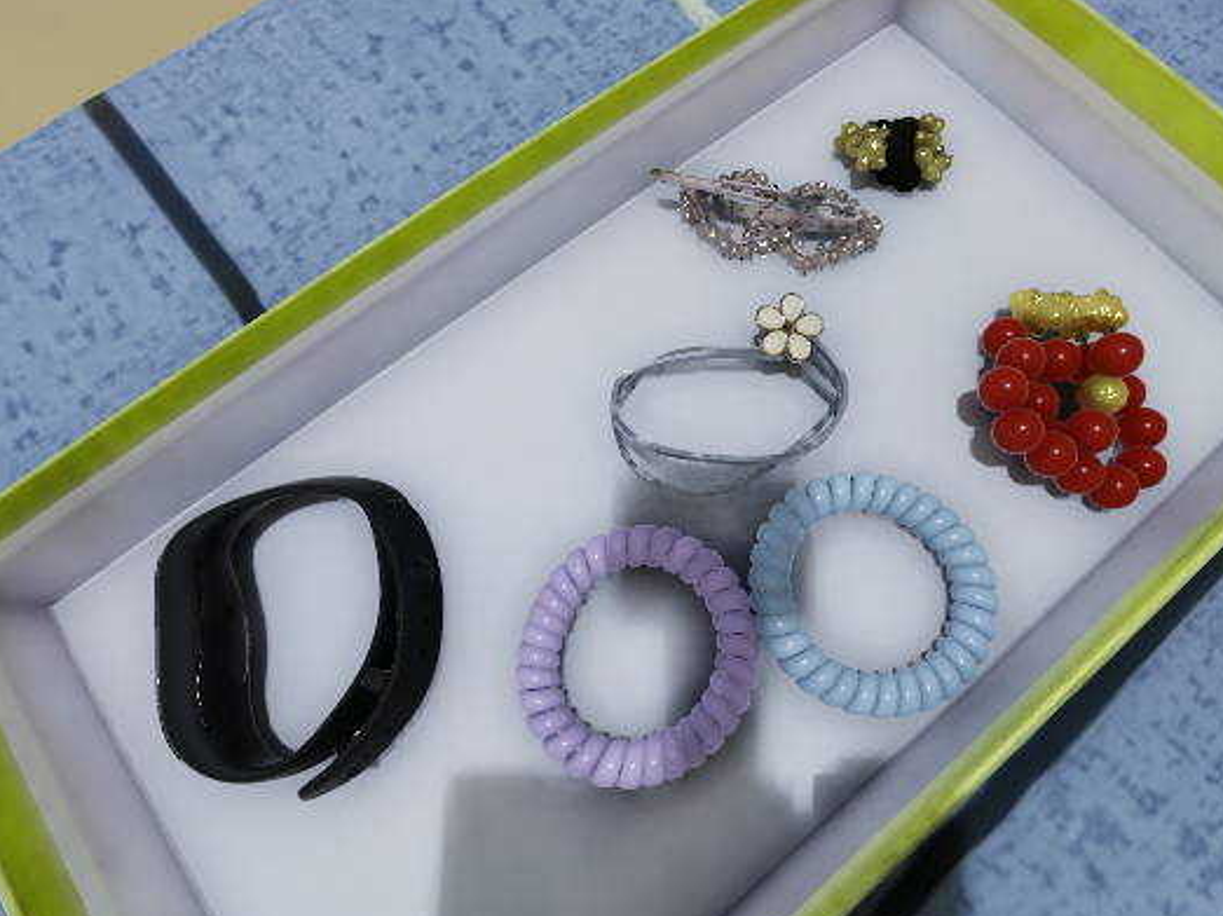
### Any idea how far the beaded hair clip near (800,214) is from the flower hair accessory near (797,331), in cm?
3.6

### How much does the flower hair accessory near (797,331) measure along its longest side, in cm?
5.8

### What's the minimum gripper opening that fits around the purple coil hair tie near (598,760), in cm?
5.2

